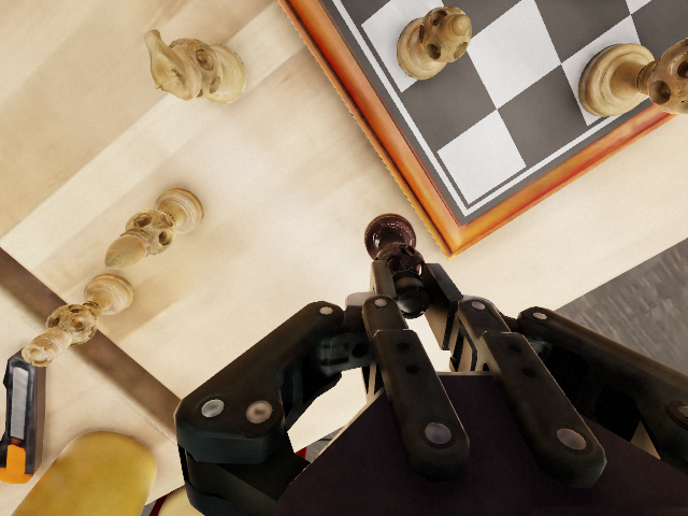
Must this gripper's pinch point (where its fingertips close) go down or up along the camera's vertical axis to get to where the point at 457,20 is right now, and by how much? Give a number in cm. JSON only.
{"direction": "up", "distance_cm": 9.7}

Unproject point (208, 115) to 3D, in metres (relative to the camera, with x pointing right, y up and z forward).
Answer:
(-0.083, 0.087, 0.226)

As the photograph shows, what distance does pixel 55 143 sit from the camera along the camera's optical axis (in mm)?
229

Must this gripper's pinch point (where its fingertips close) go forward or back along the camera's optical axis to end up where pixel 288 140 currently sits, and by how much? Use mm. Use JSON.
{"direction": "forward", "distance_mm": 64}

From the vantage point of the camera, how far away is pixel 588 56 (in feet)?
0.662

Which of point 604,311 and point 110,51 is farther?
point 604,311

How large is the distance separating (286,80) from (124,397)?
0.285 metres

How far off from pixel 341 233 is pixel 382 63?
10.9 centimetres

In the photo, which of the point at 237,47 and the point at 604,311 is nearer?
the point at 237,47

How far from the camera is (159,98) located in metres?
0.221

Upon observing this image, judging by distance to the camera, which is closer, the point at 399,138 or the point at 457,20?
the point at 457,20

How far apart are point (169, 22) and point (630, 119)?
10.68 inches

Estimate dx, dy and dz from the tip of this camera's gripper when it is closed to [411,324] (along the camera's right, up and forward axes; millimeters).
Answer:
(26, -42, 122)

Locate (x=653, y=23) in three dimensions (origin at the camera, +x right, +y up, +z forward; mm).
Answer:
(165, 126, 197)

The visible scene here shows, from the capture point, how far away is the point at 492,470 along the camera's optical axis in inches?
2.72

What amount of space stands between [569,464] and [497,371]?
27 millimetres

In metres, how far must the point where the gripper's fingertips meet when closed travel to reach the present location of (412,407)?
0.097

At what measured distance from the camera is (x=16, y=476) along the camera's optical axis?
0.322 metres

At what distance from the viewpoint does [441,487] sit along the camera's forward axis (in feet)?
0.215

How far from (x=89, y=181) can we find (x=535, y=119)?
280 millimetres

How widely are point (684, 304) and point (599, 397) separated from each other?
1.888 m

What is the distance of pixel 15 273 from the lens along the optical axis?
285mm

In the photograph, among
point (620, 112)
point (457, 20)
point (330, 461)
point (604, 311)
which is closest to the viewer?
point (330, 461)

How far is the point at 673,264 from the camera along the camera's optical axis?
140.2 centimetres

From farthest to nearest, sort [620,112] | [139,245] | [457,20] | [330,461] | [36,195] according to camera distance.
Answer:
[36,195] > [620,112] > [139,245] > [457,20] > [330,461]

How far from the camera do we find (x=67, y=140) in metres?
0.228

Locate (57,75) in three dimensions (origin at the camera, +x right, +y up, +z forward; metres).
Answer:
(-0.167, 0.106, 0.214)
